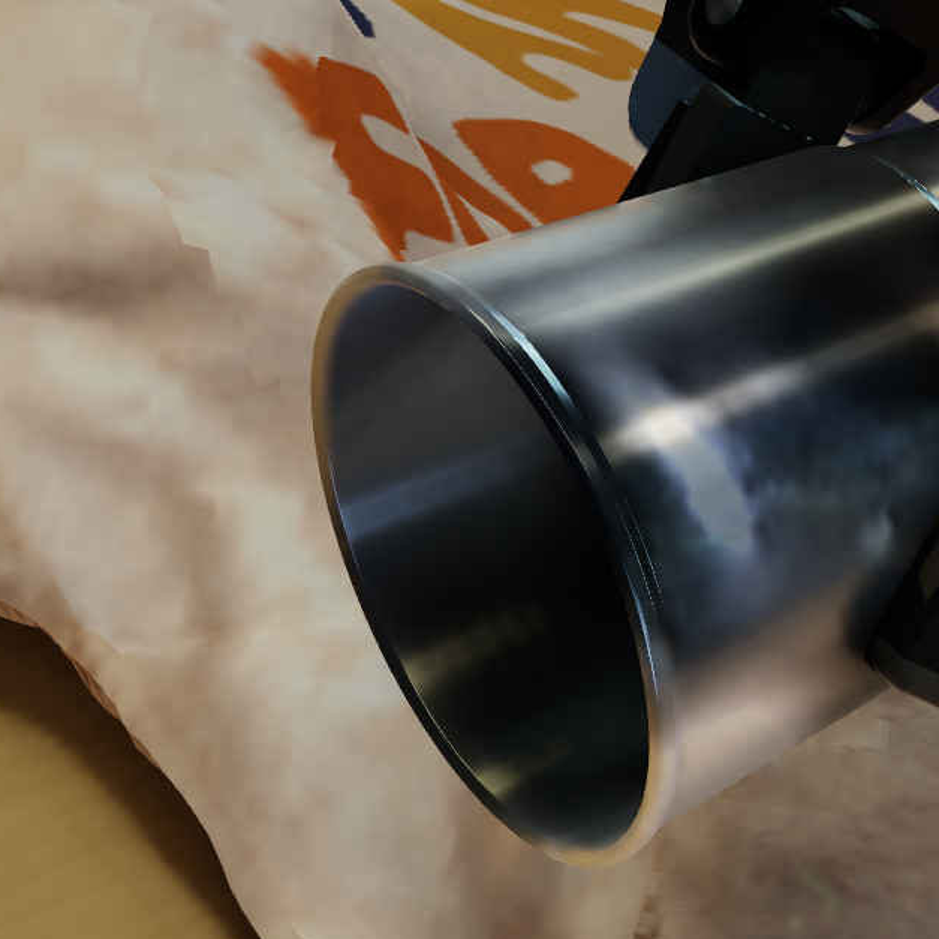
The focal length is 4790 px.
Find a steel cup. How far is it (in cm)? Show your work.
Location: (745, 432)
Edges: (672, 187), (819, 732)
Size in the image = √((819 - 672)² + (732 - 187)²) = 564 px
True size ≈ 5.6 cm
Depth = focal length × true size / size in the image = 4790 × 5.6 / 564 = 47.6 cm
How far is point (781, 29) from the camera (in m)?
0.502
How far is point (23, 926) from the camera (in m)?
0.548
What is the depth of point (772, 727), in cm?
46.9
